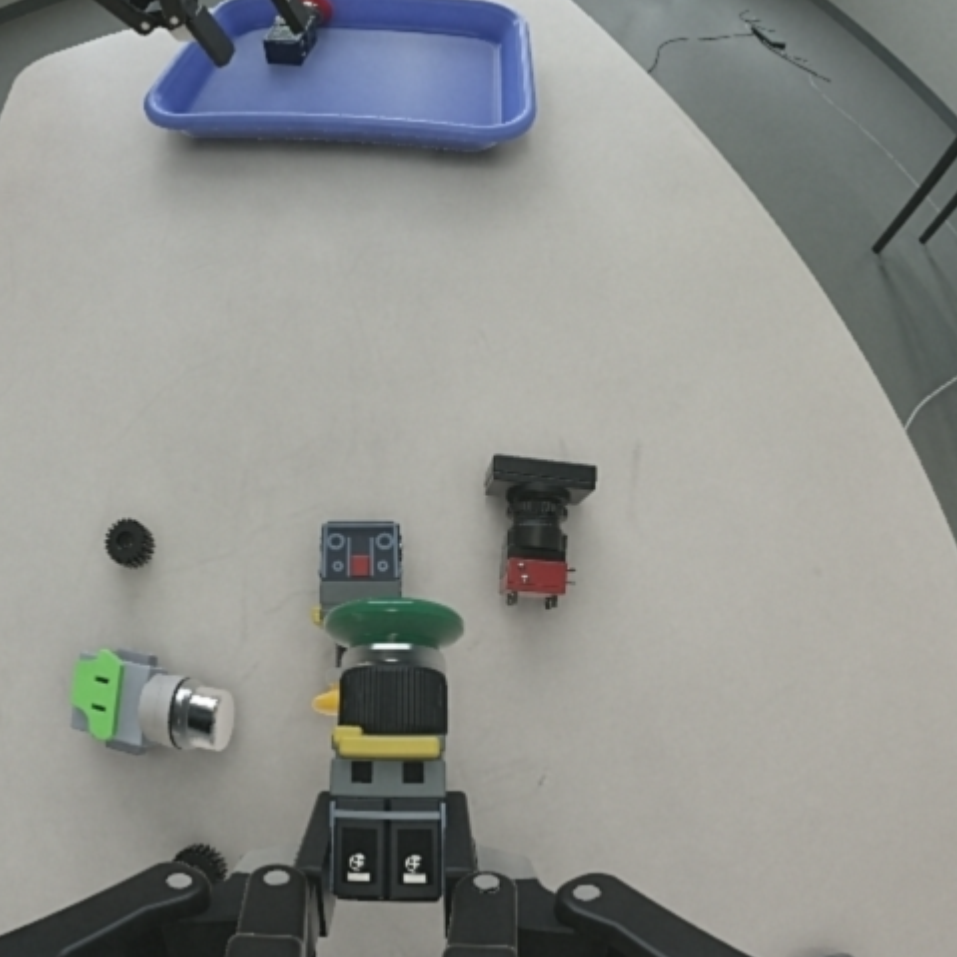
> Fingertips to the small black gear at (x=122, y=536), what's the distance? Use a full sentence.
The distance from the fingertips to the small black gear at (x=122, y=536) is 180 millimeters.
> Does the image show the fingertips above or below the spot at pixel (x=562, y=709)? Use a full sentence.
The fingertips appear below the spot at pixel (x=562, y=709) in the image.
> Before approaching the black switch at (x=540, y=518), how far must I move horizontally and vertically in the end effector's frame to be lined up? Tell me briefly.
You'd move 57 millimeters to the right and 74 millimeters up.
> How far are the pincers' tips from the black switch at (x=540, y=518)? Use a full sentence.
The straight-line distance between the gripper tips and the black switch at (x=540, y=518) is 142 millimeters.
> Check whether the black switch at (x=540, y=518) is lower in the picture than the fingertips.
No.
